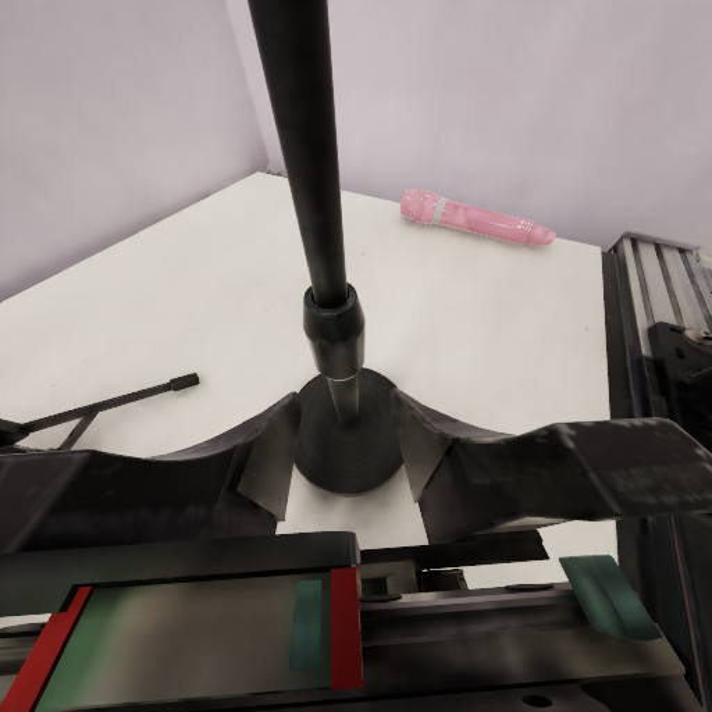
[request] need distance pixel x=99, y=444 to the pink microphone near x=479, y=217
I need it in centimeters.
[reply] 52.8 cm
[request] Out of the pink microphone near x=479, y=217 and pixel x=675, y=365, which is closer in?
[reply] pixel x=675, y=365
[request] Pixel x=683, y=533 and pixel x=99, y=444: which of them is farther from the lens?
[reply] pixel x=99, y=444
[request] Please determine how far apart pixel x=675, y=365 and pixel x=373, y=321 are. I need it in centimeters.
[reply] 30.3 cm
